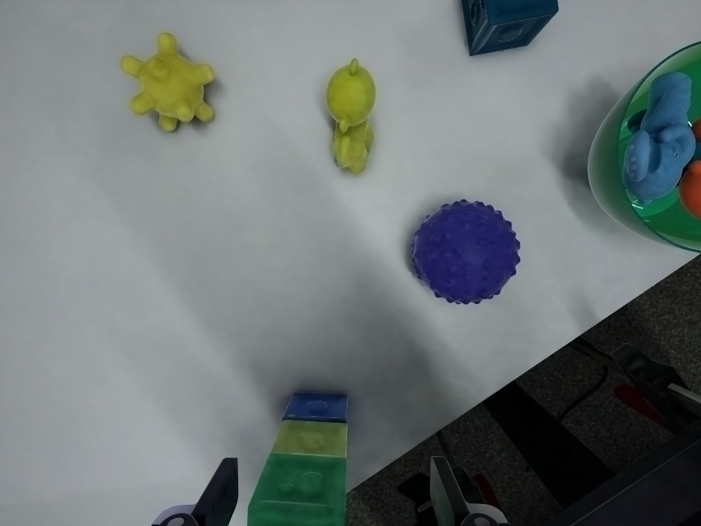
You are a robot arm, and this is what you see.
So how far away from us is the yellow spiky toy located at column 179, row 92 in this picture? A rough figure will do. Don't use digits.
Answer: Twelve inches
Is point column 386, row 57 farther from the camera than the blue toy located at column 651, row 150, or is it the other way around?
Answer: Point column 386, row 57
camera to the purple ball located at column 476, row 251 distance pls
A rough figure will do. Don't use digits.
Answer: Eleven inches
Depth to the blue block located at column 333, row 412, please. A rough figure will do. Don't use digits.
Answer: Thirteen inches
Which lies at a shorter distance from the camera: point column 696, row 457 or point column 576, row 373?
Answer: Point column 696, row 457
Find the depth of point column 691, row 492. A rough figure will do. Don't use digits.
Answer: Ten inches
